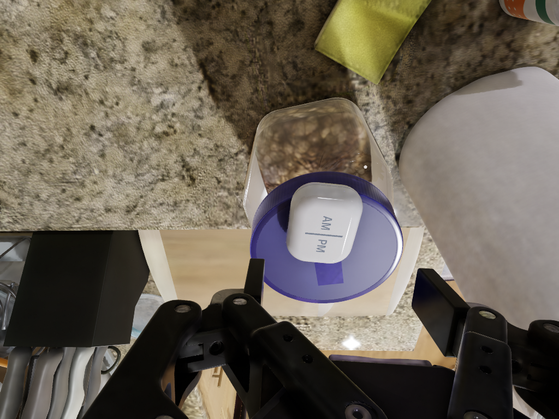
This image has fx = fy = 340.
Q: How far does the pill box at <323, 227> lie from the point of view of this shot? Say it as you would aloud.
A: twenty-one centimetres
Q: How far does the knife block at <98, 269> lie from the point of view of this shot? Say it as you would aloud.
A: fifty centimetres
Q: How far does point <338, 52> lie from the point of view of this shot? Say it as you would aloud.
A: thirty-one centimetres
